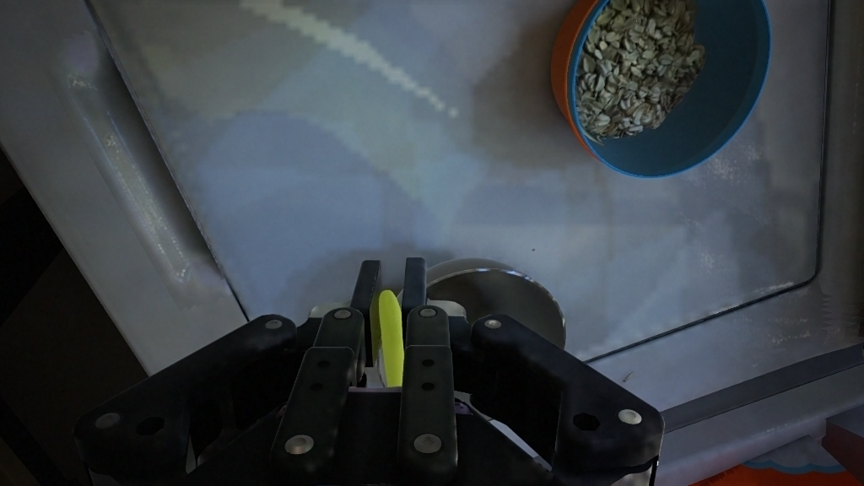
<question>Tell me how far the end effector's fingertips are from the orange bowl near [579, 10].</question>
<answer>8.1 inches</answer>
